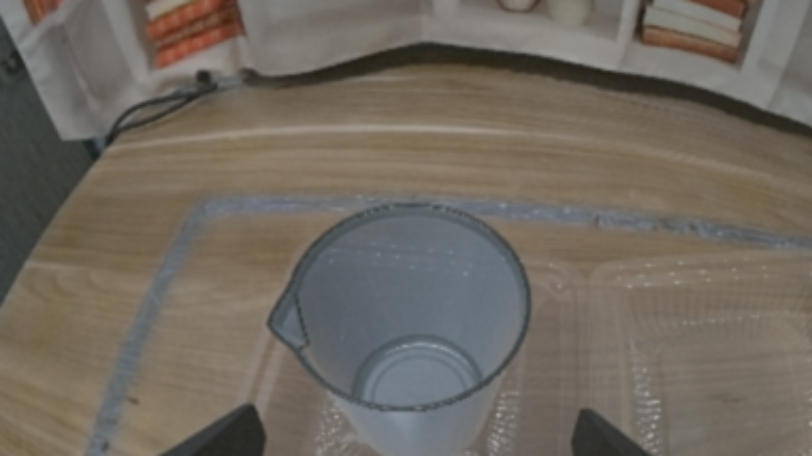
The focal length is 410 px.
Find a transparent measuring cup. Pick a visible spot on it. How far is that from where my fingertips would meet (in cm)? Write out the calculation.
Where the fingertips would meet: at (414, 428), depth ≈ 10.5 cm
Transparent measuring cup: at (452, 271), depth ≈ 16.0 cm
Forward = object depth - fingertip depth = 16.0 - 10.5 = 5.5 cm
Right of the fingertips ≈ 1.2 cm
Down from the fingertips ≈ -4.4 cm
Straight-line distance = √(forward² + right² + down²) = √(5.5² + 1.2² + (-4.4)²) = 7.1 cm
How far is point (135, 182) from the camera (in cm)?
30.5
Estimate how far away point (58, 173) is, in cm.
114.5
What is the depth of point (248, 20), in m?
0.314
